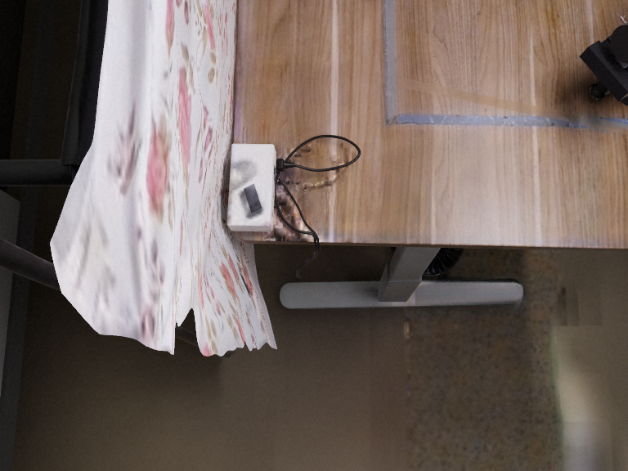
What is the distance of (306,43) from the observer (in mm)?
1330

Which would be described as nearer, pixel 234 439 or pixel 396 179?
pixel 396 179

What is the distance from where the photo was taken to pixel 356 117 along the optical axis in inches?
51.10

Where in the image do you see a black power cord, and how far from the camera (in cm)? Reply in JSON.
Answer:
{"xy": [285, 165], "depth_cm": 124.4}

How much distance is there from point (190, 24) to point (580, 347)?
1654mm

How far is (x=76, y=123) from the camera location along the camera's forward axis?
409 mm

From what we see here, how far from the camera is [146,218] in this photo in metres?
0.480

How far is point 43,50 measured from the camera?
2223mm

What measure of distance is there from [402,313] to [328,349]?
0.229 m

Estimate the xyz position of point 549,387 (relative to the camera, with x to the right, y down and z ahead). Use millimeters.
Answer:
(638, 410, 2038)

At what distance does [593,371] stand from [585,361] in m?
0.032

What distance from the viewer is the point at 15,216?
206.6 cm

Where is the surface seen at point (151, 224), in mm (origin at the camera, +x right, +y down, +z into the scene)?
(-106, -7, 490)

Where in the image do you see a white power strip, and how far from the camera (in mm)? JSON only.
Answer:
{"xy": [255, 199], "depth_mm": 1221}

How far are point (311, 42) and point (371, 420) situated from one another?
1106mm

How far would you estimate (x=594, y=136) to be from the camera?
1279 mm

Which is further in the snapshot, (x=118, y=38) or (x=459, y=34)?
(x=459, y=34)

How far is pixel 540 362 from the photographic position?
2.053 m

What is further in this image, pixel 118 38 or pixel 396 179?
pixel 396 179
